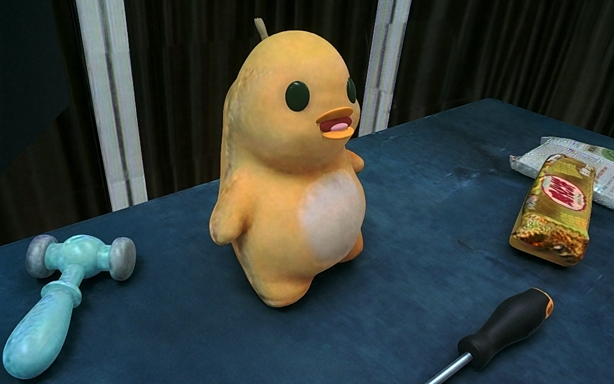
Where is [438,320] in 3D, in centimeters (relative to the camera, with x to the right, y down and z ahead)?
(10.5, 10.2, 36.5)

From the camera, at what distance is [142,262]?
0.398 meters

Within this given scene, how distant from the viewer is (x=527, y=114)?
0.809 meters

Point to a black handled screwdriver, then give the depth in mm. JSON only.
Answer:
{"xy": [483, 344], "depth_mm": 319}

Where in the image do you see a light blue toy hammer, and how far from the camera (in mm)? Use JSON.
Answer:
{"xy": [48, 327], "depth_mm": 295}

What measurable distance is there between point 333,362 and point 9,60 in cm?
31.5

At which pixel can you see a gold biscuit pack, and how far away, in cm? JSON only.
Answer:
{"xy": [543, 226], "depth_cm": 41.1}

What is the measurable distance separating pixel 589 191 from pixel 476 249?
0.451ft

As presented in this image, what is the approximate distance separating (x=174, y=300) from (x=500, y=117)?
25.40 inches

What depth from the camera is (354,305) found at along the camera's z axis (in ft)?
1.219

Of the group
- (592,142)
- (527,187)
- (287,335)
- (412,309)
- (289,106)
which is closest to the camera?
(289,106)

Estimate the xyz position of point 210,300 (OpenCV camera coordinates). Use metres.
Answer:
(-0.077, 0.087, 0.364)

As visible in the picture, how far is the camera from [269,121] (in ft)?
0.962

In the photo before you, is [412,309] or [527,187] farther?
[527,187]

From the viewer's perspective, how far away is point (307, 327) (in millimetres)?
348

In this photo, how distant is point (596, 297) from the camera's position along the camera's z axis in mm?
402

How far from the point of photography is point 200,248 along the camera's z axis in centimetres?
42.1

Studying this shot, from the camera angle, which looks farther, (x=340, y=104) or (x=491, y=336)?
(x=491, y=336)

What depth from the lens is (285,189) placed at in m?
0.320

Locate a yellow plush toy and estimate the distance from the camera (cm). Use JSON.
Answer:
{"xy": [307, 202], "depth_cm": 31.9}

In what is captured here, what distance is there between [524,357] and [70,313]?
0.329 meters
